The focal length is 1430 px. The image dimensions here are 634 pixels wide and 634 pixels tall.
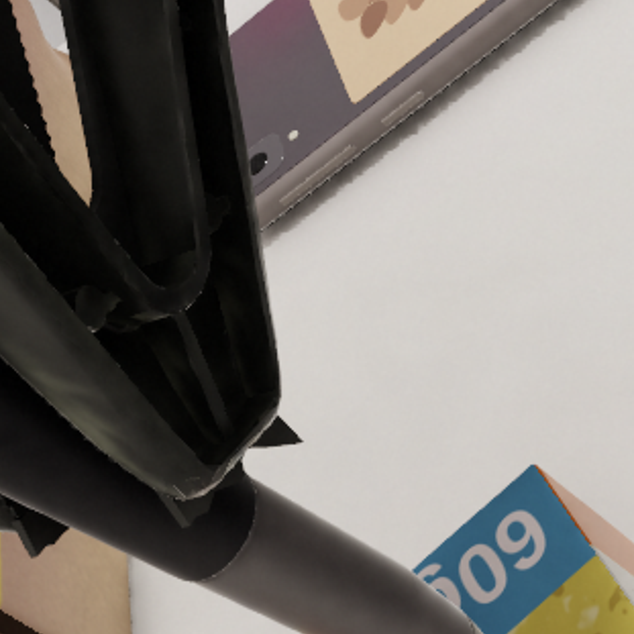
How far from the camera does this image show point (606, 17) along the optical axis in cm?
34.7

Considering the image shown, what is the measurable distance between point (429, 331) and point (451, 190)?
40 mm

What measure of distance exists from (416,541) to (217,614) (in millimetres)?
55

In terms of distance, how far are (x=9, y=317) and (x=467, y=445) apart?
8.87 inches

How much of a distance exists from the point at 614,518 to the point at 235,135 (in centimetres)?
18.6

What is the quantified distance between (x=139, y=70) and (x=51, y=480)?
30 millimetres

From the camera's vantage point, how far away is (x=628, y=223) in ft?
1.015

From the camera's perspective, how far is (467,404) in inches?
12.32

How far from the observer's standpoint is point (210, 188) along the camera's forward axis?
0.357 feet

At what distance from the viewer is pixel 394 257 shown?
35.2 cm

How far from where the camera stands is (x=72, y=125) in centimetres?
45.9

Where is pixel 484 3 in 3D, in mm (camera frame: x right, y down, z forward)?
(43, -80, 362)

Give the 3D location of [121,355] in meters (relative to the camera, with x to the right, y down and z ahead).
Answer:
(-0.014, 0.003, 0.101)

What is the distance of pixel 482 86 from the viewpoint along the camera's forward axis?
364mm

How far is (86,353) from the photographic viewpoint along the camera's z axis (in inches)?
3.58

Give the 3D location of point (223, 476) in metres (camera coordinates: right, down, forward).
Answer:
(-0.007, 0.011, 0.102)

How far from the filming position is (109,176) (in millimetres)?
104
